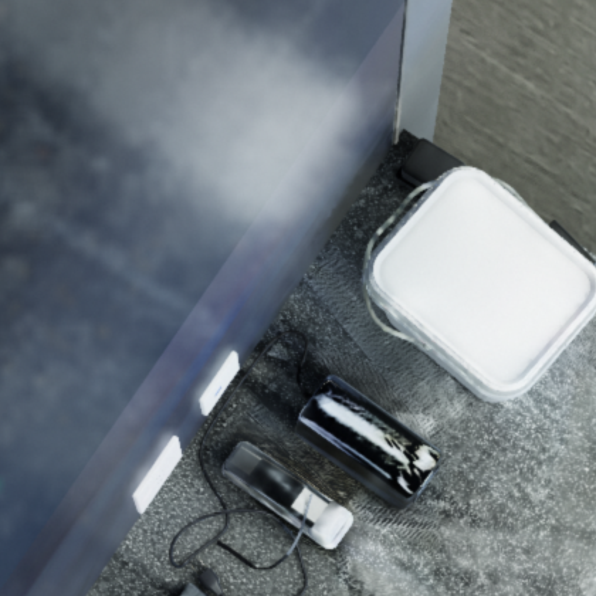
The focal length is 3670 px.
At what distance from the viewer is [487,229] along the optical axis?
4193 mm

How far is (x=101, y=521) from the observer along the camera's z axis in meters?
4.069

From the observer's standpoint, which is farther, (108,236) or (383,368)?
(383,368)

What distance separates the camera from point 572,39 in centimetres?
535.7

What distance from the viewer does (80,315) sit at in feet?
10.079

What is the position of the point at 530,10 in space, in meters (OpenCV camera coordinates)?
(0.339, -0.420, 5.364)

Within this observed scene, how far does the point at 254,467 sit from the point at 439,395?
25.0cm

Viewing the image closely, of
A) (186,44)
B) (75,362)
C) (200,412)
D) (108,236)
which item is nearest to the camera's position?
(186,44)

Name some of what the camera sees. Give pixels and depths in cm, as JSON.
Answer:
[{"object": "black electric pencil sharpener", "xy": [337, 423], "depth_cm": 430.1}]

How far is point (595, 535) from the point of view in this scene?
172.32 inches

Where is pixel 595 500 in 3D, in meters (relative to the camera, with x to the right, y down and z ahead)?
(0.356, 0.242, 4.384)

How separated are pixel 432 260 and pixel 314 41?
0.873 meters

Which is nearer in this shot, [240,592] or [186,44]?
[186,44]

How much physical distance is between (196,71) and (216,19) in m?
0.073

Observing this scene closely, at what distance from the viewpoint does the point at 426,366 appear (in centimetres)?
441.2

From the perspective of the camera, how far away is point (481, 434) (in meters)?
4.398

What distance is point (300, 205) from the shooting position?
397.9 centimetres

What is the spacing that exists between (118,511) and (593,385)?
24.70 inches
